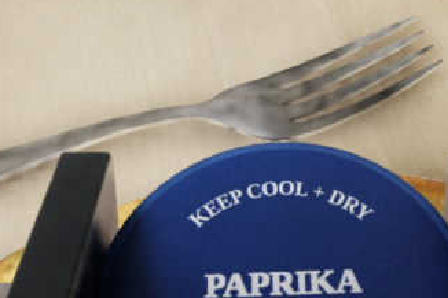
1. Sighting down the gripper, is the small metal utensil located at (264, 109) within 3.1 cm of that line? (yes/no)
No.
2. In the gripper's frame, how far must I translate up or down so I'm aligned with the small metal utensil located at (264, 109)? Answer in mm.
Down: 61 mm.
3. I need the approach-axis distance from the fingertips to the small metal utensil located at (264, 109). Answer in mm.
Roughly 137 mm.
